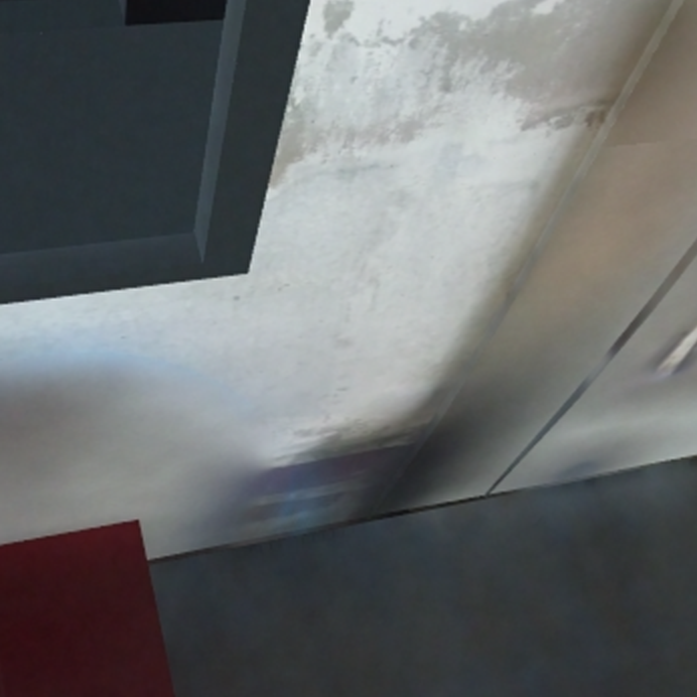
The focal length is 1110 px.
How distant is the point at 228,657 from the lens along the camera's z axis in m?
1.457

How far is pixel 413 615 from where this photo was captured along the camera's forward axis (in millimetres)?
1540

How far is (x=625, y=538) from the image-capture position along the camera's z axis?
1.669m

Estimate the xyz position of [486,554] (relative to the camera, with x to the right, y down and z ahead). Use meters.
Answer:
(0.198, 0.298, 1.609)

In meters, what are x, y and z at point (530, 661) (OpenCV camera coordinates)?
(0.250, 0.431, 1.541)

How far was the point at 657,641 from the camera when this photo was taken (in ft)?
5.234

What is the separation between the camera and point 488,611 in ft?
5.136

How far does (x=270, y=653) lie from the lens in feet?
4.827

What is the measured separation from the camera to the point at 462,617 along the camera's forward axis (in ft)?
5.095

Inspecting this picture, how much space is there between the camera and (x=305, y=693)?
4.770 feet

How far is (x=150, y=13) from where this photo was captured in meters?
0.584

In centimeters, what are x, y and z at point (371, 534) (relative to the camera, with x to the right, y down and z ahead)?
(3.2, 26.6, 158.7)
